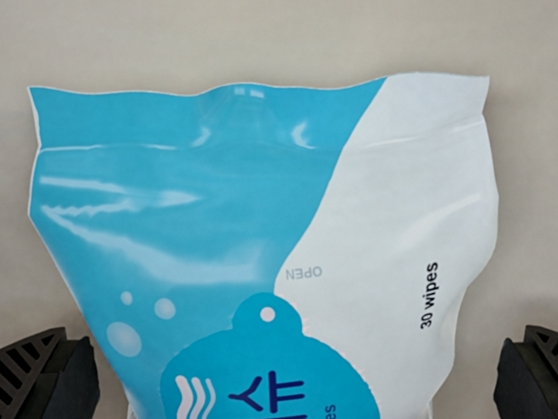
Q: What is the depth value of the spot at [342, 313]?
a. 109 millimeters
b. 170 millimeters
c. 71 millimeters
d. 46 millimeters
A: a
Q: is the spot at [331, 116] further away than 200 millimeters from cam
a. Yes
b. No
A: b
Q: I'm checking: the wet wipes pack at [257, 211] further than 51 millimeters from the camera?
a. No
b. Yes
A: b
Q: How far is the spot at [396, 327] from the wet wipes pack at [257, 211]?
a. 32 millimeters
b. 47 millimeters
c. 22 millimeters
d. 68 millimeters
A: a
Q: What is the distance between the camera and the spot at [133, 52]?
a. 140 millimeters
b. 473 millimeters
c. 257 millimeters
A: a
Q: The spot at [495, 4]: more than 300 millimeters from the lens or not?
a. Yes
b. No
A: b
Q: For this image, determine the depth of the spot at [396, 327].
a. 24 millimeters
b. 52 millimeters
c. 112 millimeters
d. 11 millimeters
A: c
